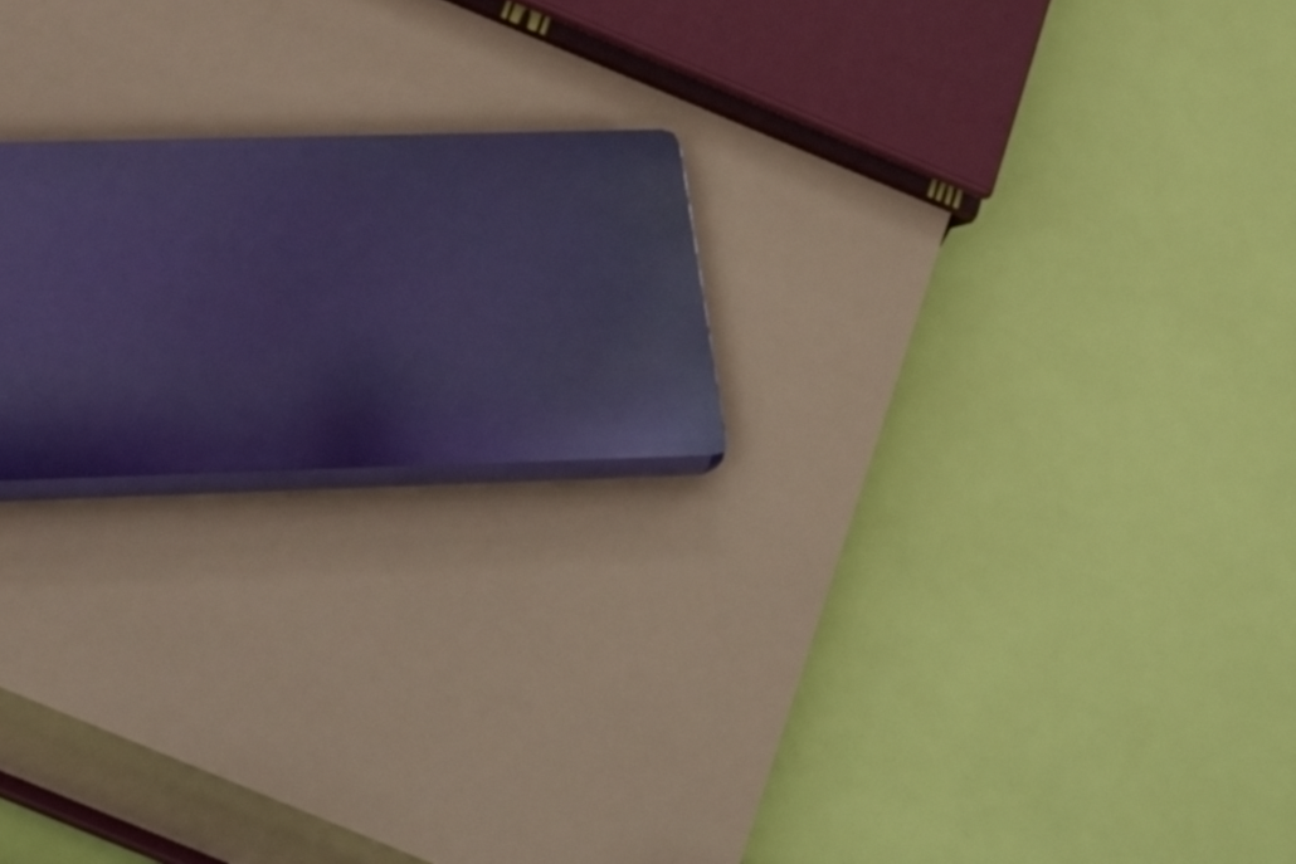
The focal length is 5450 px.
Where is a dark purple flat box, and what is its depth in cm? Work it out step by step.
Location: (324, 252)
Endpoints: (266, 137), (279, 491)
Size in the image = √((279 - 266)² + (491 - 137)²) = 354 px
Real size ≈ 6.3 cm
Distance from the camera = focal length · real size / size in the image = 5450 · 6.3 / 354 = 97.0 cm
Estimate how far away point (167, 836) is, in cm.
92.9
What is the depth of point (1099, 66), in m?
1.041
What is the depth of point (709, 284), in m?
0.956
